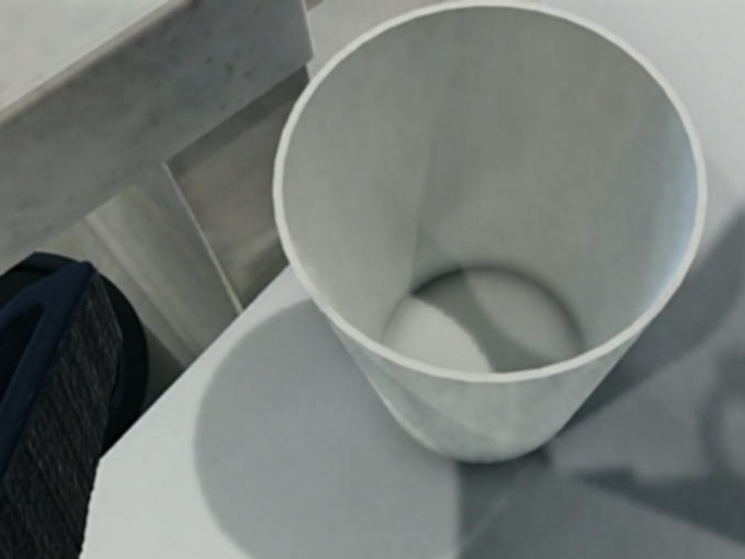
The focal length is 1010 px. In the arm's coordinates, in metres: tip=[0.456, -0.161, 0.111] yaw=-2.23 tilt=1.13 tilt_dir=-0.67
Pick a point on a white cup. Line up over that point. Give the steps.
White cup: at (463, 167)
Spot straight below the gripper: (501, 516)
Gap right in the picture: about -0.006 m
Gap up in the picture: about 0.071 m
Picture right, in the arm's axes = (cos(yaw), sin(yaw)) = (cos(-2.23), sin(-2.23)) = (-0.612, -0.790)
Picture up, in the arm's axes = (-sin(yaw), cos(yaw)) = (0.790, -0.612)
Move = gap right * picture right + gap up * picture up = -0.006 * (-0.612, -0.790) + 0.071 * (0.790, -0.612) = (0.060, -0.039) m
New position = tip + move = (0.456, -0.161) + (0.060, -0.039) = (0.516, -0.200) m
Distance to move = sqrt(0.060^2 + (-0.039)^2) = 0.072 m
Lined up before moving (within 0.02 m)? 0.072 >= 0.02, so no
